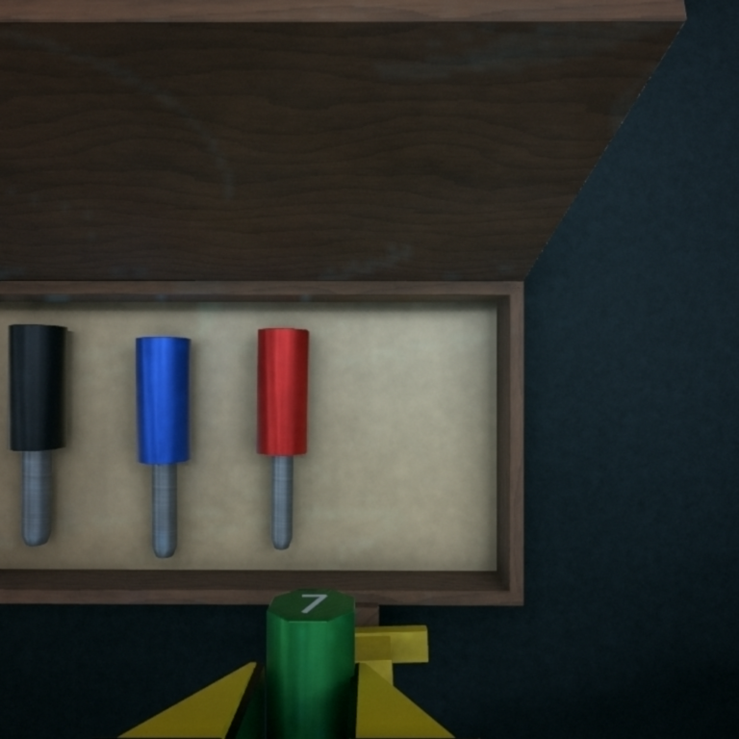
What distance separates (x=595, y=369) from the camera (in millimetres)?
236

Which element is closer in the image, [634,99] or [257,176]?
[634,99]

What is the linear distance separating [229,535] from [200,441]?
0.038 m

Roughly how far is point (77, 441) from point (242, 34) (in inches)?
7.01

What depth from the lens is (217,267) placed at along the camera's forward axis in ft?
0.653

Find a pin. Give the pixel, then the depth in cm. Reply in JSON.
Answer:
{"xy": [165, 395], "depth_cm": 21.4}

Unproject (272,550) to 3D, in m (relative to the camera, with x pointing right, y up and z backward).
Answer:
(-0.037, -0.069, -0.231)

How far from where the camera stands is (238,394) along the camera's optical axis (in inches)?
9.13

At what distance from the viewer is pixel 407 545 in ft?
0.758

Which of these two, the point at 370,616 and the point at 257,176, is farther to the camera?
the point at 370,616

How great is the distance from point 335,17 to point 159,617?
21.9cm

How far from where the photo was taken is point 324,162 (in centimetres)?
14.1

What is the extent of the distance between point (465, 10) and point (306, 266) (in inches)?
4.20

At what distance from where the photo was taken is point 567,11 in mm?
101

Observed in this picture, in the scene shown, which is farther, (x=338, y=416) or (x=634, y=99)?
(x=338, y=416)

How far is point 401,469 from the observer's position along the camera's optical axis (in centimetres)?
23.1

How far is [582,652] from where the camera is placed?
23.5cm

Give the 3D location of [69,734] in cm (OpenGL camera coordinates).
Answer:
(-11.7, -14.2, -23.6)
